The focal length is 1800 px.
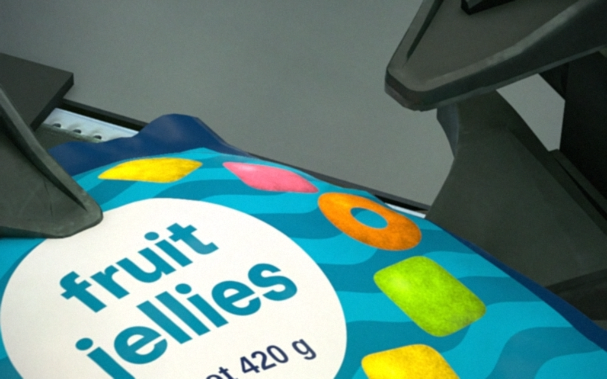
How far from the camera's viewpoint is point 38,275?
0.380m

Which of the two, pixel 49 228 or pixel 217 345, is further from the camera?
pixel 49 228

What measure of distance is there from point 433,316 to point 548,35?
2.82 inches

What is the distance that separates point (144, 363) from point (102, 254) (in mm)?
34

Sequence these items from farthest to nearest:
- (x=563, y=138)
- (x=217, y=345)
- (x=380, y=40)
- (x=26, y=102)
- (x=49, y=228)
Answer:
(x=380, y=40), (x=26, y=102), (x=563, y=138), (x=49, y=228), (x=217, y=345)

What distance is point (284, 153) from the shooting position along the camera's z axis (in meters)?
0.875

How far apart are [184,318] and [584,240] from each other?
154 millimetres

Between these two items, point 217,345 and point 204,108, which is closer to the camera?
point 217,345

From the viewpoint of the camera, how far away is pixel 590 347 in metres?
0.407

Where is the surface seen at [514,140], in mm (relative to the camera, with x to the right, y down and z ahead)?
(61, -14, 521)

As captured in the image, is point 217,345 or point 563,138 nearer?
point 217,345

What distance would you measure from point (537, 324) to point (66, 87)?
52.7cm

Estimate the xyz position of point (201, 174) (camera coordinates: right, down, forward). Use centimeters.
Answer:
(-2.4, -0.4, 42.2)

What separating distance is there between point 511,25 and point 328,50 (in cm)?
51.6

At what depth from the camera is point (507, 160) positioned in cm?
51.3

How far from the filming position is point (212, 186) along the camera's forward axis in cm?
41.5

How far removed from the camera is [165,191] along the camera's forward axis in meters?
0.408

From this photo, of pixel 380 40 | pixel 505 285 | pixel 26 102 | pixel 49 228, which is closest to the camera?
pixel 49 228

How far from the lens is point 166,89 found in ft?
2.985

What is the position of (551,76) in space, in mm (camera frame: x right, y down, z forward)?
(74, -34, 540)

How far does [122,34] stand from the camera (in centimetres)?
94.4

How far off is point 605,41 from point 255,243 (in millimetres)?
99

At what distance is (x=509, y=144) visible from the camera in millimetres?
519
